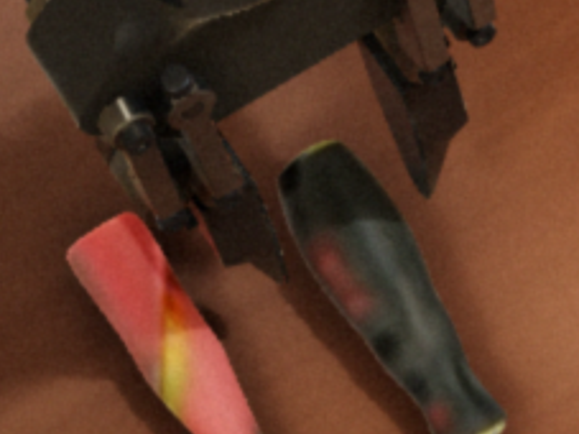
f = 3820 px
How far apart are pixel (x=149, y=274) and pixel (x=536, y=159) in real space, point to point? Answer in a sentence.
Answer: It comes to 97 mm.
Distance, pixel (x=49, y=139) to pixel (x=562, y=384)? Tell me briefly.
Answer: 133 mm or so.
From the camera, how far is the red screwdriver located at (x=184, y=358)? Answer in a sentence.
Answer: I'd estimate 867 mm.
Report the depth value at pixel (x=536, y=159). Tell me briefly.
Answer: Depth: 896 mm.
